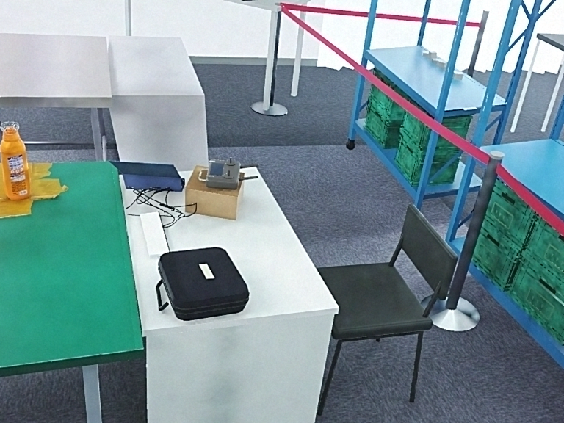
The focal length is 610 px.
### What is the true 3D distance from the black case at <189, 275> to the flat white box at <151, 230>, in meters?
0.42 meters

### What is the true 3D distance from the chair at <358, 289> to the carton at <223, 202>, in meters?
0.67 meters

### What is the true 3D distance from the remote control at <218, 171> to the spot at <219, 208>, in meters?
0.15 meters

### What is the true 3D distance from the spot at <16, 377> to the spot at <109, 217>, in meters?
0.84 meters

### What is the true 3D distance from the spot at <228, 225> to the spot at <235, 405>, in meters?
0.67 meters

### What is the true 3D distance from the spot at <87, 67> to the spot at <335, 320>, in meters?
2.23 meters

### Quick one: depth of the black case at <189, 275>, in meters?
1.88 meters

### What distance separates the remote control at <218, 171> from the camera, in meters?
2.37 meters

